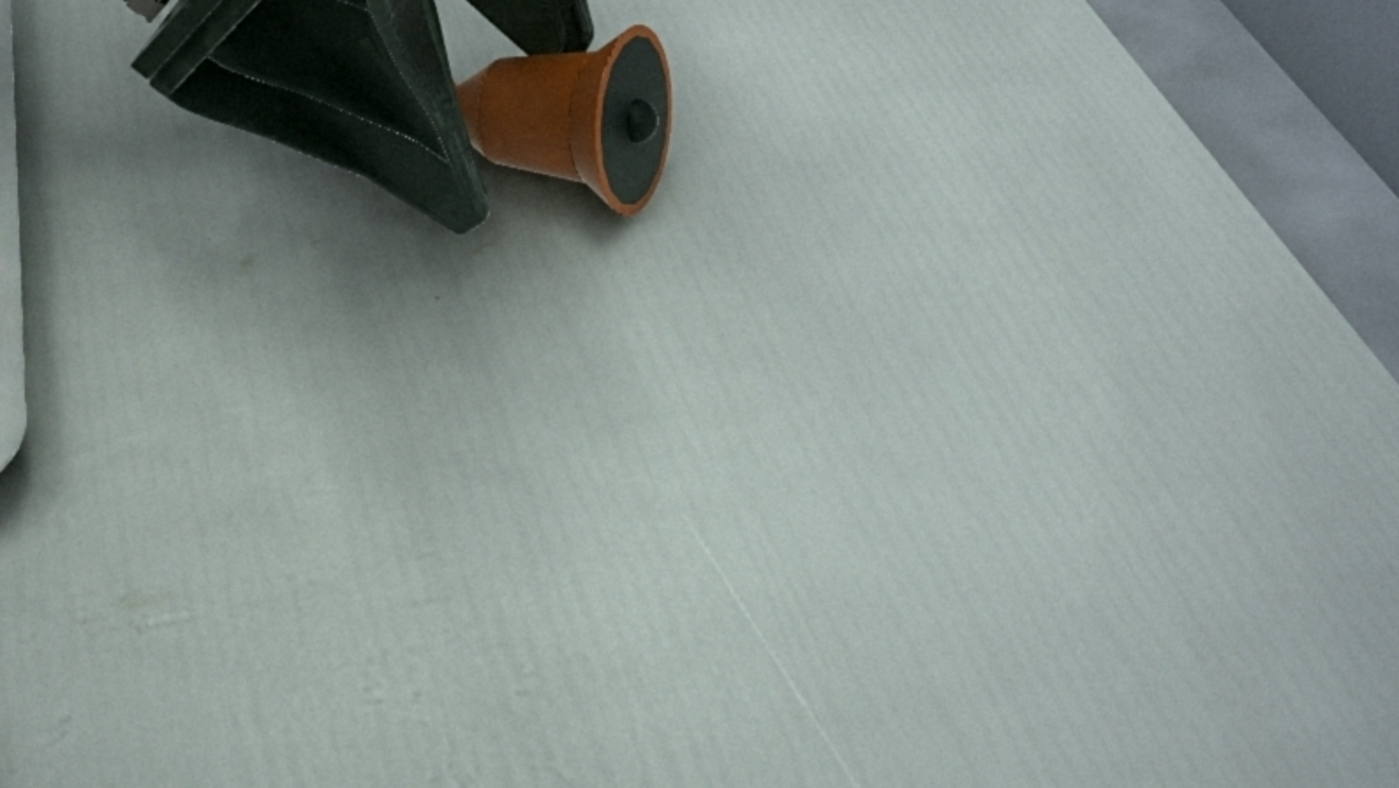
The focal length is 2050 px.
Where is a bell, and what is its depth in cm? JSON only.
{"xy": [624, 85], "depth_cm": 48.1}
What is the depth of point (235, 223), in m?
0.483
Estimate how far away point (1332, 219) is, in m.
0.521
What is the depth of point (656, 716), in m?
0.381
